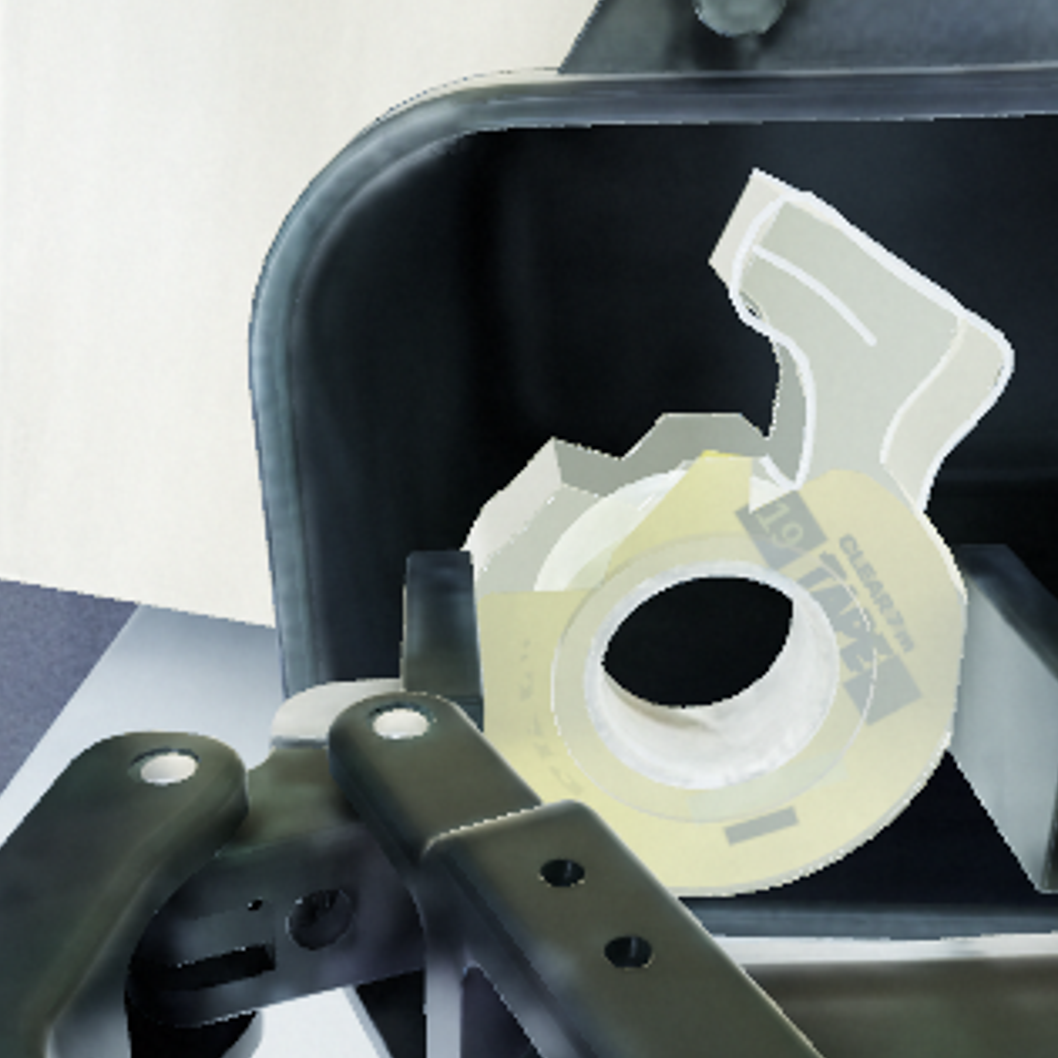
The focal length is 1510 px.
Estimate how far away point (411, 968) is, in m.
0.126
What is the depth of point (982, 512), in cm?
34.7
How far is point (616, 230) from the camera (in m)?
0.350
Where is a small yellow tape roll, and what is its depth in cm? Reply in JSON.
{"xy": [921, 371], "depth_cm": 14.9}
